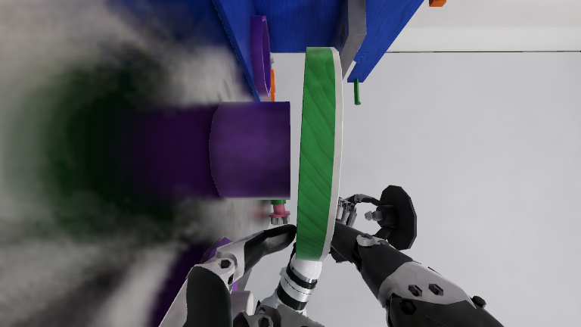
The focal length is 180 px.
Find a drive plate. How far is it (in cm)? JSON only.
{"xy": [403, 232], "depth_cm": 25.3}
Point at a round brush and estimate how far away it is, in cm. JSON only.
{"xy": [278, 213], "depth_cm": 37.9}
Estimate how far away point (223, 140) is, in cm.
10.5
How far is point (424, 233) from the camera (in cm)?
82.9
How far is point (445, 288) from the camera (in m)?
0.060
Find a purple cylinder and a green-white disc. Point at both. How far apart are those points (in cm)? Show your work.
Purple cylinder: pixel (250, 146), depth ≈ 10.4 cm
Green-white disc: pixel (310, 241), depth ≈ 8.4 cm
Offset across the image ≈ 5.5 cm
Depth offset = 10.4 - 8.4 = 2.0 cm
Straight-line distance = √(offset across the image² + depth offset²) = √(5.5² + 2.0²) = 5.9 cm
